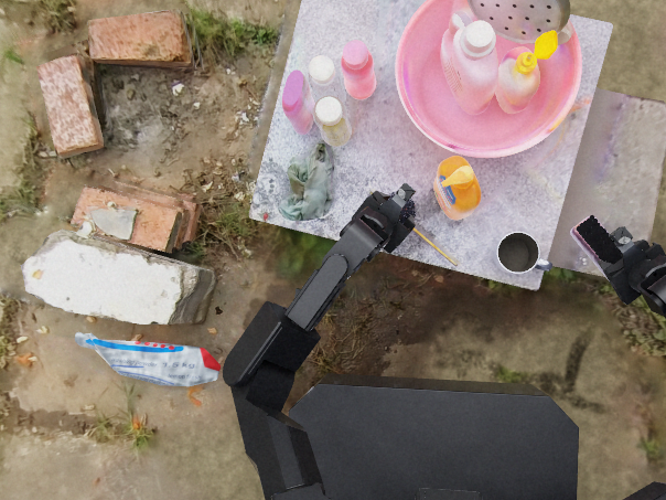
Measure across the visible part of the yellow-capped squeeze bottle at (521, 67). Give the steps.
Real size ≈ 8.2 cm
Opposite edges: (501, 58), (540, 76)
Apparent size = √((540 - 501)² + (76 - 58)²) = 43 px
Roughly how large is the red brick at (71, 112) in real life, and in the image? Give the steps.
Real size ≈ 24.1 cm
Opposite edges: (59, 58), (81, 154)
Apparent size = √((81 - 59)² + (154 - 58)²) = 98 px
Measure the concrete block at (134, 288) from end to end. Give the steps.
Real size ≈ 40.3 cm
Opposite edges: (28, 259), (197, 306)
Apparent size = √((197 - 28)² + (306 - 259)²) = 175 px
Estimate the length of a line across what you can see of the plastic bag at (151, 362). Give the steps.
Real size ≈ 27.6 cm
Opposite edges: (100, 356), (219, 370)
Apparent size = √((219 - 100)² + (370 - 356)²) = 120 px
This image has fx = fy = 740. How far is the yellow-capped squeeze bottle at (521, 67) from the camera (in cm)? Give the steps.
Depth = focal length · real size / apparent size = 740 · 8.2 / 43 = 141.1 cm
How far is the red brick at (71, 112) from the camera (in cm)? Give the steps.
Depth = focal length · real size / apparent size = 740 · 24.1 / 98 = 182.0 cm
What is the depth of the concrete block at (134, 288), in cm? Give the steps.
Depth = focal length · real size / apparent size = 740 · 40.3 / 175 = 170.4 cm
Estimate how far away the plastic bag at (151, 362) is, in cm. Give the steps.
Depth = focal length · real size / apparent size = 740 · 27.6 / 120 = 170.2 cm
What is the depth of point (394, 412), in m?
1.564
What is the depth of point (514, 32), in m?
1.389
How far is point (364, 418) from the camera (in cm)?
157.0
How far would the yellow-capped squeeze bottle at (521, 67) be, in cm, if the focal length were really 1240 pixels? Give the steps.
Depth = focal length · real size / apparent size = 1240 · 8.2 / 43 = 236.5 cm
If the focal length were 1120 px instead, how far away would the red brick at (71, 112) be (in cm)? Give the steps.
Depth = focal length · real size / apparent size = 1120 · 24.1 / 98 = 275.4 cm
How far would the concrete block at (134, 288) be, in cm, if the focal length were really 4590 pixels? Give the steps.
Depth = focal length · real size / apparent size = 4590 · 40.3 / 175 = 1057.0 cm
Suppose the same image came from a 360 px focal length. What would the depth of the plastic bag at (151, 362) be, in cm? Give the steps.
Depth = focal length · real size / apparent size = 360 · 27.6 / 120 = 82.8 cm
